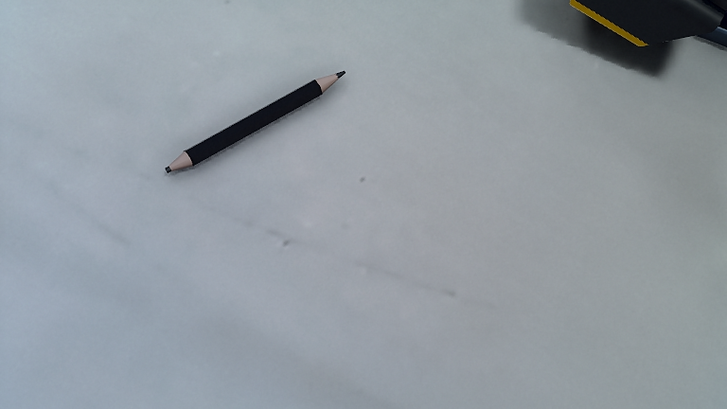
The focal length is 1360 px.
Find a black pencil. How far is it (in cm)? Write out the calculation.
Position in the image: (261, 116)
Endpoints: (165, 171), (345, 71)
Size in pixels = √((345 − 165)² + (171 − 71)²) = 206 px
Physical size ≈ 8.1 cm
Distance from the camera = focal length × physical size ÷ size in pixels = 1360 × 8.1 ÷ 206 = 53.5 cm
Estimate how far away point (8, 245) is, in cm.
49.7
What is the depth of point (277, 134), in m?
0.525
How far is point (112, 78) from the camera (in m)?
0.529
